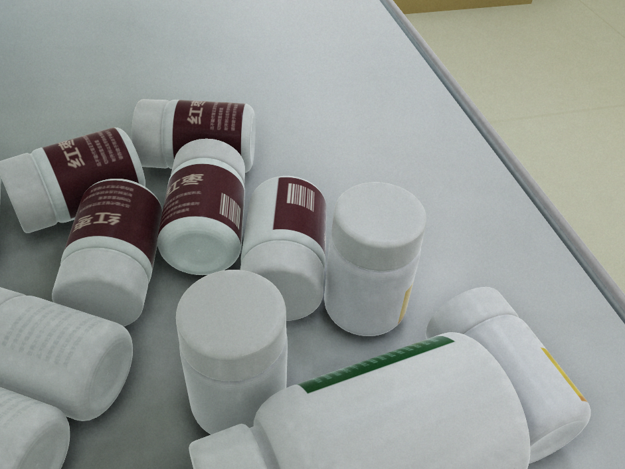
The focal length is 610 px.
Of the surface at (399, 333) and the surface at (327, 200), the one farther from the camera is the surface at (327, 200).
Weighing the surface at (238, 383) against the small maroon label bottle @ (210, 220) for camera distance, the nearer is the surface at (238, 383).
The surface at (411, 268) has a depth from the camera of 21 cm.
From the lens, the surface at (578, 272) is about 27 cm away.
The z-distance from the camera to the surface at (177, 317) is 18 cm.
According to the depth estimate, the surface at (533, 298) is 26 cm from the camera.
